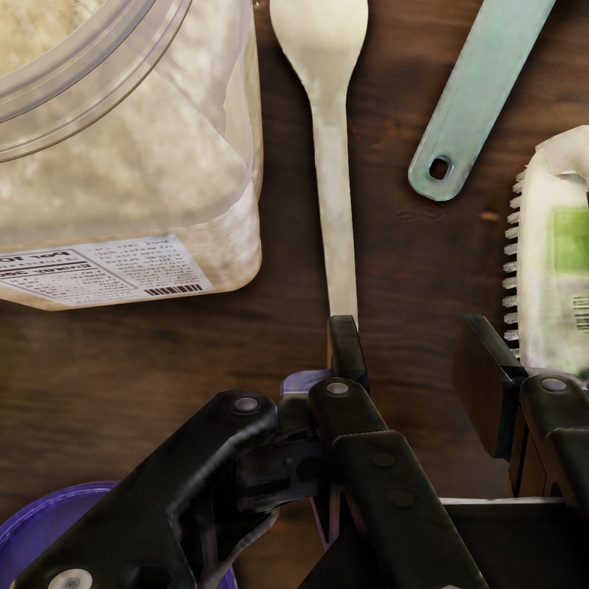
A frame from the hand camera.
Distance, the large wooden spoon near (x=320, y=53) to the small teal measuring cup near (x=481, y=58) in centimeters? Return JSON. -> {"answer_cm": 6}
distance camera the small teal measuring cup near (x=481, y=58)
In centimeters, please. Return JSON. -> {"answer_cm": 22}
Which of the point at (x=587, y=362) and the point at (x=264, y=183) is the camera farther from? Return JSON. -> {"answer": "point at (x=264, y=183)"}
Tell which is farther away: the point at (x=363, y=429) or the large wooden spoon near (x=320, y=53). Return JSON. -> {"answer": "large wooden spoon near (x=320, y=53)"}
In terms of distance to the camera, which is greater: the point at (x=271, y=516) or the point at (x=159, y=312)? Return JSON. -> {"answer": "point at (x=159, y=312)"}
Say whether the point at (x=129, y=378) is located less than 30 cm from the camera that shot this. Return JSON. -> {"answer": true}
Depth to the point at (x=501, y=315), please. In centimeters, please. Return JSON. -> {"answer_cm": 23}
